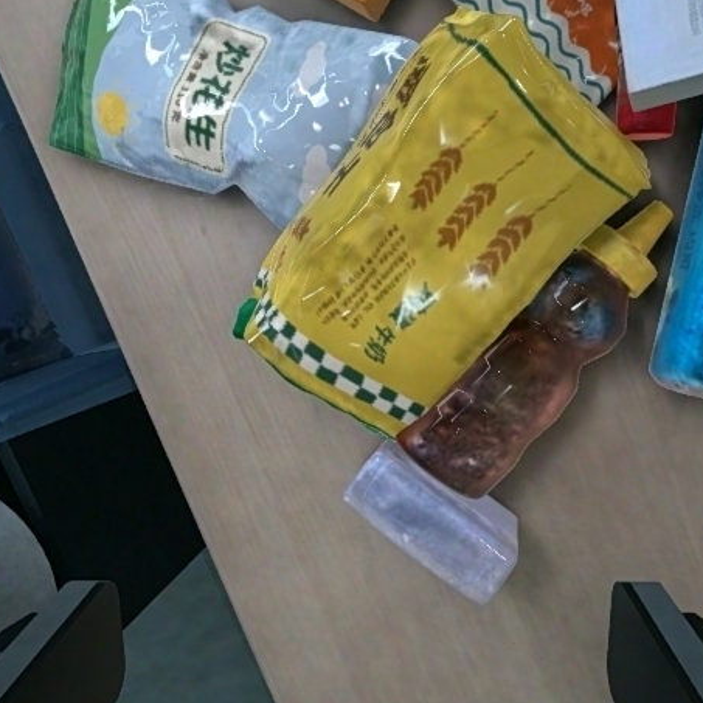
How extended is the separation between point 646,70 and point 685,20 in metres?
0.019

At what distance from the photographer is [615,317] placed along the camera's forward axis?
11.52 inches

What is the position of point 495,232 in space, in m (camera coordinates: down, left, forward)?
(-0.047, -0.057, 0.269)

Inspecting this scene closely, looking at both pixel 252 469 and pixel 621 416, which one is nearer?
pixel 621 416

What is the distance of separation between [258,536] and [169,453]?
0.226ft

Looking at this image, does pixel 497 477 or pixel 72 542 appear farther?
pixel 72 542

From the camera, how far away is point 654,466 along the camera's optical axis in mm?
342

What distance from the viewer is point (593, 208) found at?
271 millimetres

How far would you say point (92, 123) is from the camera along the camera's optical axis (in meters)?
0.353

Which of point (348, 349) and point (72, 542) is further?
point (72, 542)

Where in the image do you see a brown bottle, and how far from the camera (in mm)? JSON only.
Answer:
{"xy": [536, 342], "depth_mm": 296}

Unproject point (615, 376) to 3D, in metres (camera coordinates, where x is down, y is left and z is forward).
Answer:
(0.013, -0.135, 0.340)

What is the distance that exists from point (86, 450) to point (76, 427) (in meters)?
0.017

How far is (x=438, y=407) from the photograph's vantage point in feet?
0.990

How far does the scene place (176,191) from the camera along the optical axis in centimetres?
37.6

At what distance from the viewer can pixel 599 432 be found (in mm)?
346

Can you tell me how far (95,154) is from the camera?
36.7cm

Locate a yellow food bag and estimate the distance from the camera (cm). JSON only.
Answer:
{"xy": [536, 176], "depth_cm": 26.0}

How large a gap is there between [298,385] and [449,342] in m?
0.066
